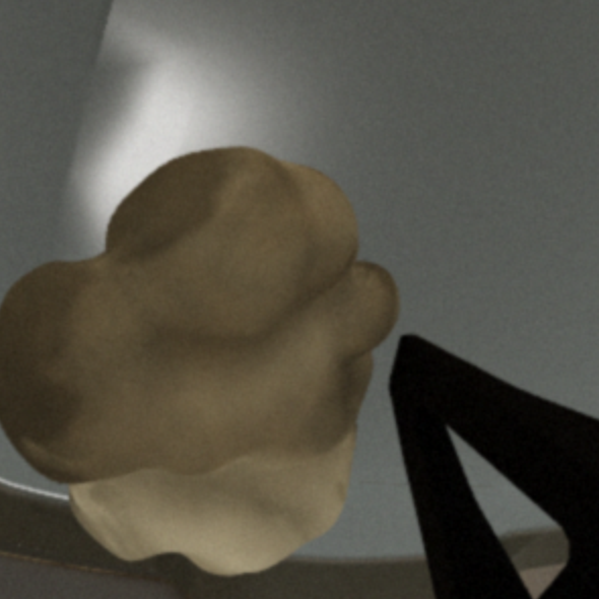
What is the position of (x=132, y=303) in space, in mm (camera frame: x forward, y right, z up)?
(80, -23, -1)

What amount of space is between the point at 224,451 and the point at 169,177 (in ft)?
0.143

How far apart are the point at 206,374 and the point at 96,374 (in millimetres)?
17

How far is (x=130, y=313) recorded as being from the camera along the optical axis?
0.080 metres

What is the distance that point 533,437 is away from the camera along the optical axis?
75 millimetres

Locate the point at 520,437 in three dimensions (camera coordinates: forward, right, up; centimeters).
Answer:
(7.8, 3.1, -1.9)

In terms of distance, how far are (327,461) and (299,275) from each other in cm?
5.6

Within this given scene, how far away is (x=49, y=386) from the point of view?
0.243 feet

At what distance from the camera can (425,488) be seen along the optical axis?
108mm

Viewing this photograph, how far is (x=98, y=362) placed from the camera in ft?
0.250

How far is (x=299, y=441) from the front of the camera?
112mm

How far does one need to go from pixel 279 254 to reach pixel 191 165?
0.73 inches

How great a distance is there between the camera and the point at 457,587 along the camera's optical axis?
3.75 inches

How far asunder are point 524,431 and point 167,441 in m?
0.052

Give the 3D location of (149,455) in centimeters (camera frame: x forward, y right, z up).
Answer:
(9.1, -2.3, -2.5)

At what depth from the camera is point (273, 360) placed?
94 mm

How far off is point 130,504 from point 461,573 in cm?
6.4

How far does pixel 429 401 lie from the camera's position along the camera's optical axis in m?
0.106
